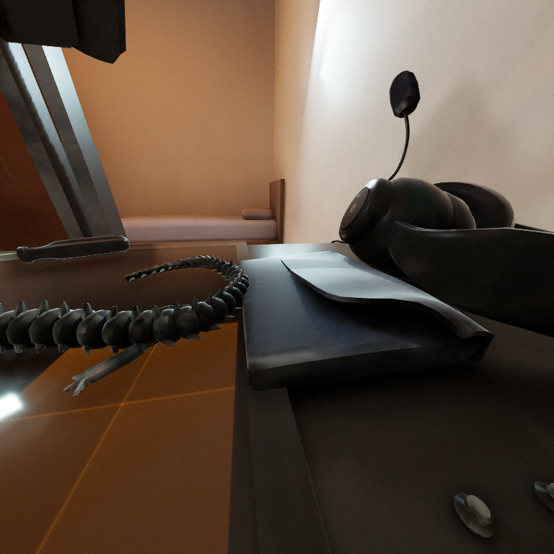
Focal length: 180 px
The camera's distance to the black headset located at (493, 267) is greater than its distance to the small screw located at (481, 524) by 4.2cm.
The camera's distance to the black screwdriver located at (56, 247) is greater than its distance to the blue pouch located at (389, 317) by 8.6cm.
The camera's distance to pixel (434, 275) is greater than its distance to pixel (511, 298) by 2.2cm.
